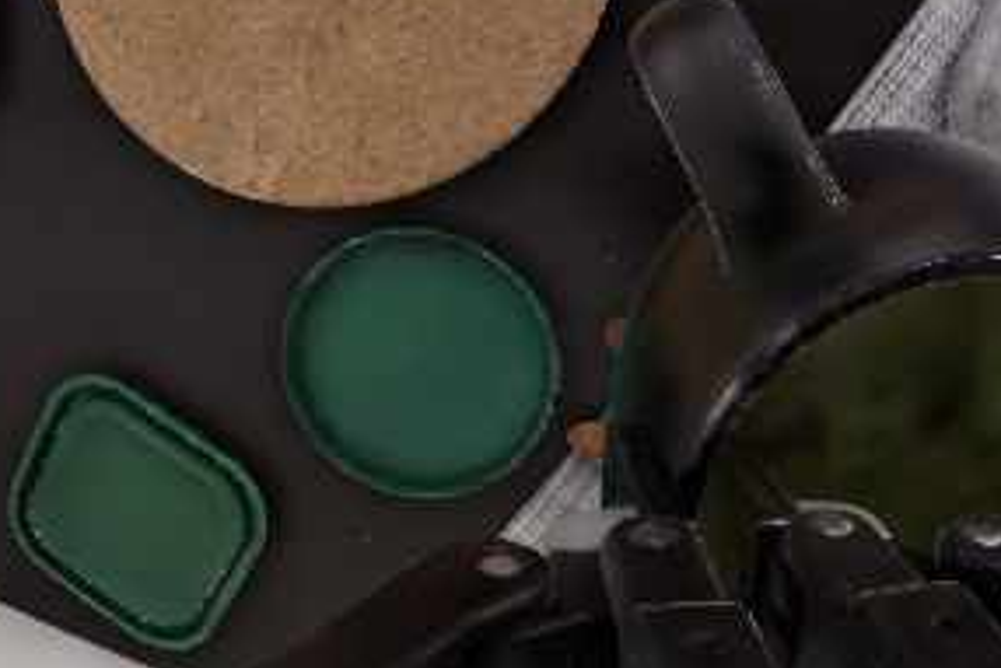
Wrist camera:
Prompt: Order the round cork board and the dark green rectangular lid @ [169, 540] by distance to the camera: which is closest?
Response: the round cork board

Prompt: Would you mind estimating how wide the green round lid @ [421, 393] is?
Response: 3.5 in

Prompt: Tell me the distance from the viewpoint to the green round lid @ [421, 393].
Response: 13.1 in

